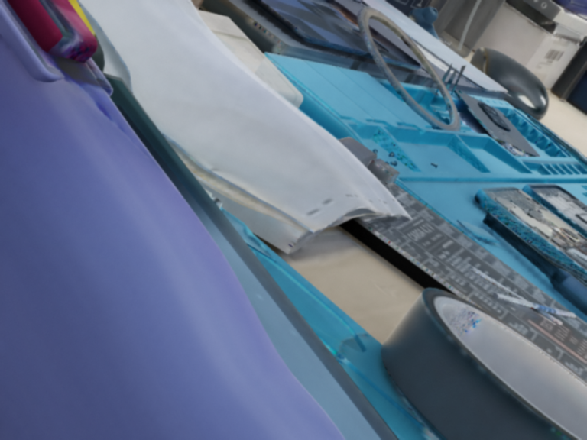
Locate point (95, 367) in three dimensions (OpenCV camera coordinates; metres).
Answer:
(-0.027, 0.020, 0.194)

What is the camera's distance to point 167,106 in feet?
1.588

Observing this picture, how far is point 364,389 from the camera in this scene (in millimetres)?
393

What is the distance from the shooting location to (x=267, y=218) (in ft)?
1.511

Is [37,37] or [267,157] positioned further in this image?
[267,157]

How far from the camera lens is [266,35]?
0.712 meters

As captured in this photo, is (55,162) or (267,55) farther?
(267,55)

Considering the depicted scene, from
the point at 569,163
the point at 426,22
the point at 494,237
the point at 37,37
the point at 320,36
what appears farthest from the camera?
the point at 426,22

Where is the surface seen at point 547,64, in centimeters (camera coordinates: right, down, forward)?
(22.8, -13.9, 129.1)

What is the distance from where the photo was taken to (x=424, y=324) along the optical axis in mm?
401

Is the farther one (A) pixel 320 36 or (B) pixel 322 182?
(A) pixel 320 36

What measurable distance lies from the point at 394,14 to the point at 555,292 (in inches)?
17.04

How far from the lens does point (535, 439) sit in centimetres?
37.5

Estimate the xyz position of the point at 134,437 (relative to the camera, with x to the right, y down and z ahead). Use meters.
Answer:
(-0.021, 0.029, 0.191)

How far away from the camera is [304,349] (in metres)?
0.311

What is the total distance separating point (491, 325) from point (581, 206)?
0.416 metres

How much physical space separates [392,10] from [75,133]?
858mm

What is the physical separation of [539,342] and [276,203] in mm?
122

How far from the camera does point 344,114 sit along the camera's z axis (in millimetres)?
659

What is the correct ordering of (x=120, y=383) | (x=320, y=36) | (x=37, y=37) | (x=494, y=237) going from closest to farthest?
(x=120, y=383), (x=37, y=37), (x=494, y=237), (x=320, y=36)

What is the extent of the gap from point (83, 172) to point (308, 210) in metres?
0.265

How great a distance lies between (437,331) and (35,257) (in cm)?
21.1

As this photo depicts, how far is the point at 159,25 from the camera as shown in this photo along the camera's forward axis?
0.517 m
